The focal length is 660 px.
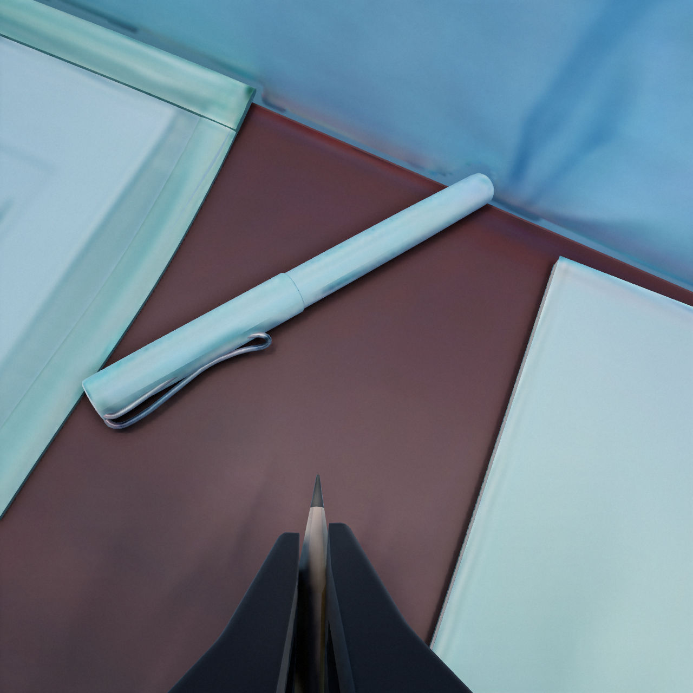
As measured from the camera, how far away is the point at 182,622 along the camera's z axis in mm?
166

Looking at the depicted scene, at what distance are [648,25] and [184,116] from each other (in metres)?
0.142

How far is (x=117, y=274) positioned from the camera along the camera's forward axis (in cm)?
19.9

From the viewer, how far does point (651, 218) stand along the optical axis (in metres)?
0.205

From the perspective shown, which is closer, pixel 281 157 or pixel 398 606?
pixel 398 606

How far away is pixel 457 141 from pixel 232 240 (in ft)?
0.262

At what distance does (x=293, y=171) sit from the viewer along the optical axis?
22.0cm

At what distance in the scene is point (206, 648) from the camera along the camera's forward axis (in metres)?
0.164

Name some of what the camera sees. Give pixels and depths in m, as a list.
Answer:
- pen (405, 233): 0.200 m

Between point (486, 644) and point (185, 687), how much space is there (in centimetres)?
11.6

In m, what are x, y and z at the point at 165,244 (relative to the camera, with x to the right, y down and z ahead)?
(-0.056, -0.032, 0.204)

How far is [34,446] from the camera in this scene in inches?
7.03

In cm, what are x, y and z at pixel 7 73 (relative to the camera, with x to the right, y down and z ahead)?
(-11.6, -9.3, 22.6)

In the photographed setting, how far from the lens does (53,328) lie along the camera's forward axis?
192 mm

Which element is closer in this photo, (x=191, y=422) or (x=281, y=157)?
(x=191, y=422)

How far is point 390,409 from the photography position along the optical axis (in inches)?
7.49

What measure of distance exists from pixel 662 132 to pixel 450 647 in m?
0.144

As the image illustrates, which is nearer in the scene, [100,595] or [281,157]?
[100,595]
